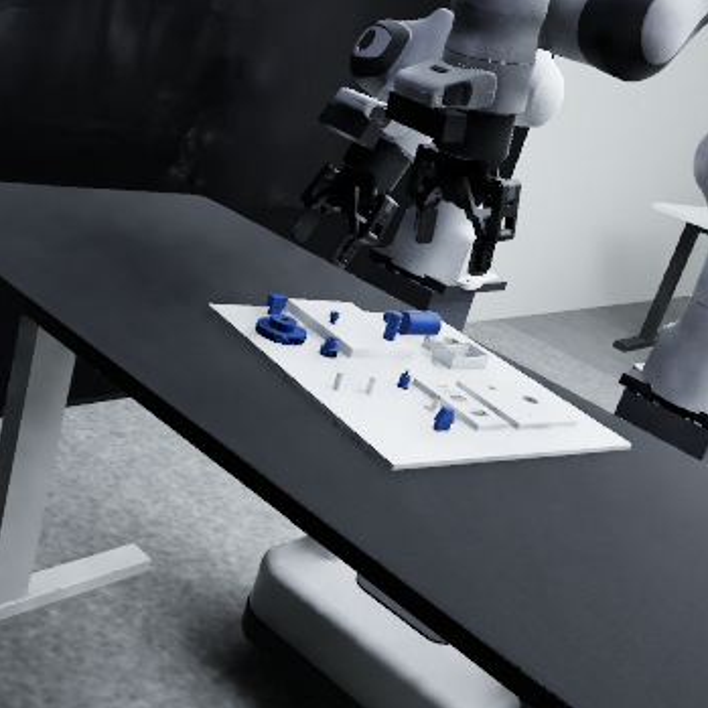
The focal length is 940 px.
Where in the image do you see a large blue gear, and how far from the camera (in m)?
(264, 325), 1.117 m

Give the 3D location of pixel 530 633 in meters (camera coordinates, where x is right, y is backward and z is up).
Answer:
(0.132, -0.706, -0.210)

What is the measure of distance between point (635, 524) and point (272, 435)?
37.4 centimetres

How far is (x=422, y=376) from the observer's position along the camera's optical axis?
1.144 meters

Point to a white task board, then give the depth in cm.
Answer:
[396,429], 97.3 cm

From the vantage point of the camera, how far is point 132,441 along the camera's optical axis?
240.5cm

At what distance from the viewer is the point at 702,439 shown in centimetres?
130.8

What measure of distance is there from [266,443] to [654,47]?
19.42 inches

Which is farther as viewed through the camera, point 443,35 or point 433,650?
point 433,650

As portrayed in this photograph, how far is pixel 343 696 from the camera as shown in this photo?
1.574 metres

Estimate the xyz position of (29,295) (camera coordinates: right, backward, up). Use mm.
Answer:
(-358, -1037, 65)

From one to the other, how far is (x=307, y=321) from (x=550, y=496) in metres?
0.401

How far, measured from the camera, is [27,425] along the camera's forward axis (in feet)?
5.016

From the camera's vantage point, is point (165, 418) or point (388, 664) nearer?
point (165, 418)

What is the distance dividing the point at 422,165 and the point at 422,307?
23.77 inches

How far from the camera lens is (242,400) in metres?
0.942

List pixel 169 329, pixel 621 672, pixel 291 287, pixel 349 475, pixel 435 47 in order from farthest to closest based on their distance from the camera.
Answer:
1. pixel 291 287
2. pixel 435 47
3. pixel 169 329
4. pixel 349 475
5. pixel 621 672

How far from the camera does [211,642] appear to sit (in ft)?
5.840

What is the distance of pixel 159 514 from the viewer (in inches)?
83.86
